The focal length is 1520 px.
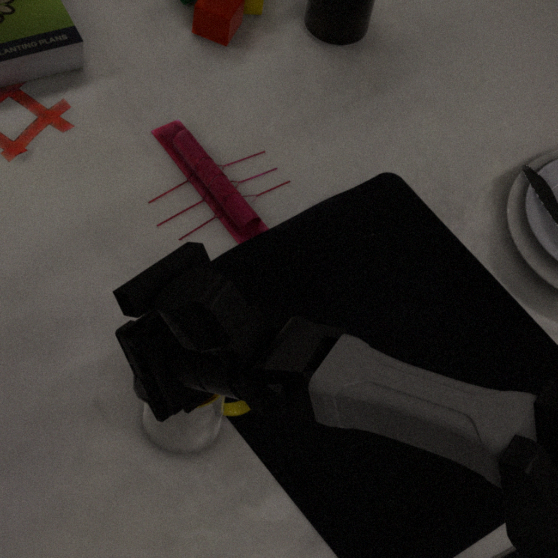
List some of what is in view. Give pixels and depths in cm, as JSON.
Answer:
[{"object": "knife", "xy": [536, 181], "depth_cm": 181.3}, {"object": "pink holder", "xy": [205, 182], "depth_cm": 177.3}]

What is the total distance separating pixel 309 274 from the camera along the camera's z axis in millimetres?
1734

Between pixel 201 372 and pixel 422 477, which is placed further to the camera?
pixel 422 477

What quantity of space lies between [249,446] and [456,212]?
0.41m

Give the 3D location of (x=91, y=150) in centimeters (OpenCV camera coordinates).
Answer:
(-22.2, -15.3, 180.2)

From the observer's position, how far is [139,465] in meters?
1.57

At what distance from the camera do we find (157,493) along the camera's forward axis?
1554 millimetres

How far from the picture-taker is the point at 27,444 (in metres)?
1.57

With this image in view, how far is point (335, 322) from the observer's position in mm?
1700

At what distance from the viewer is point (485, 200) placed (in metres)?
1.83

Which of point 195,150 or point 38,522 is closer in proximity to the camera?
point 38,522

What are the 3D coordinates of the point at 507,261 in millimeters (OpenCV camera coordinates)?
(267, -20, 1783)

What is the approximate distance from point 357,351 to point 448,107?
723mm

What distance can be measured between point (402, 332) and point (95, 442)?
1.209ft

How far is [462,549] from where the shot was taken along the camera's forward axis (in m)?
1.56

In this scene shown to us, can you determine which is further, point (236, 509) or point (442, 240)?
point (442, 240)

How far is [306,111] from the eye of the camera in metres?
1.88

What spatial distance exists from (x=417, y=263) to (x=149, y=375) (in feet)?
1.50
